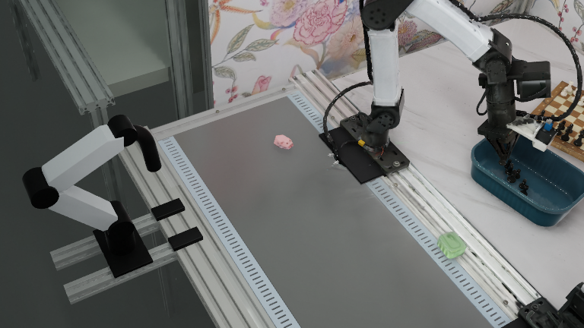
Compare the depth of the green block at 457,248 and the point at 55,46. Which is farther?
The point at 55,46.

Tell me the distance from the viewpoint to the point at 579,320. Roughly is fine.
1.1 metres.

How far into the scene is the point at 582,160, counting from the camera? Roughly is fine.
1.5 metres.

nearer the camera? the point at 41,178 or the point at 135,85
The point at 41,178.

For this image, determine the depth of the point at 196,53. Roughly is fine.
1.7 metres.

